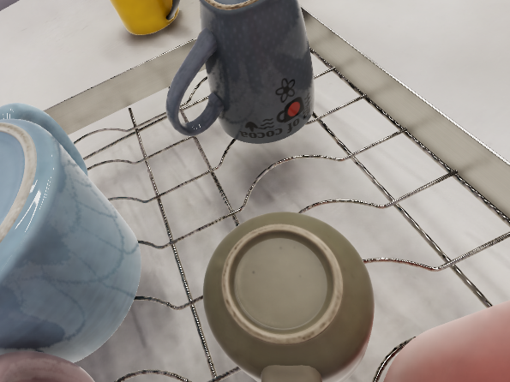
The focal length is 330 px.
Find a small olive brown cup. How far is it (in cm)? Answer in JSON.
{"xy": [257, 313], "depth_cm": 10.9}
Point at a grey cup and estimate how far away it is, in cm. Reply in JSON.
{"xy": [258, 92], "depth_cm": 18.6}
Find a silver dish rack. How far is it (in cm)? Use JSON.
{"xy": [490, 175], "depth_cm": 15.5}
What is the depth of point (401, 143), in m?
0.25
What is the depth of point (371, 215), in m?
0.23
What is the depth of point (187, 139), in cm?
24.3
